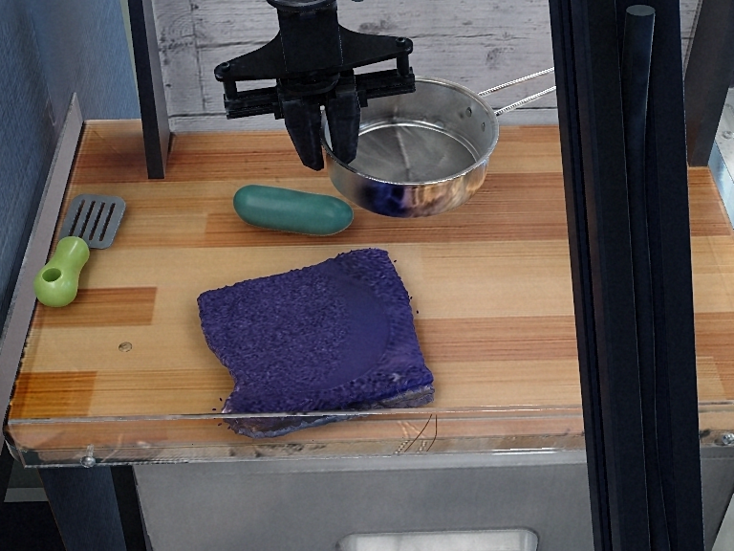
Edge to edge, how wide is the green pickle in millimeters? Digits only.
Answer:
24
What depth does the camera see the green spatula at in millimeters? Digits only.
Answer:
606
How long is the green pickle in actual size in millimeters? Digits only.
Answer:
70
